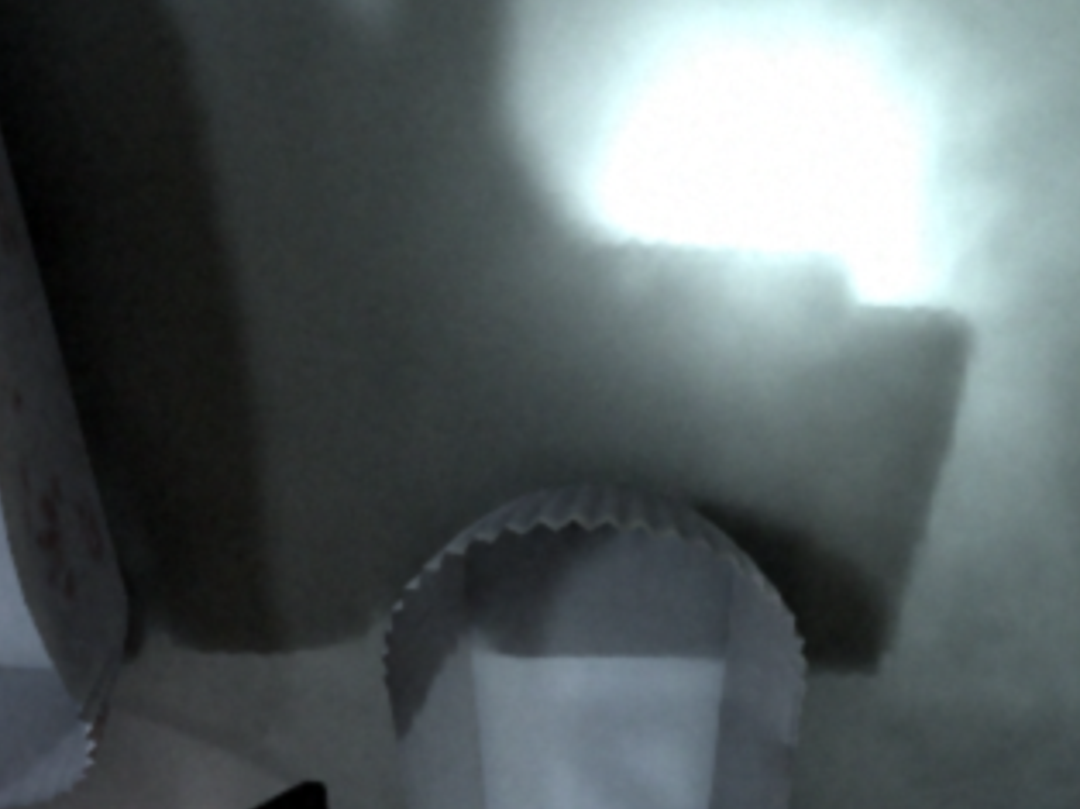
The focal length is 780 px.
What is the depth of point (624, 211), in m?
0.110
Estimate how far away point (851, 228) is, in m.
0.110
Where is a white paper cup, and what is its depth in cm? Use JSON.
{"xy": [579, 683], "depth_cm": 15.1}
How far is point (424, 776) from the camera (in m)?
0.133
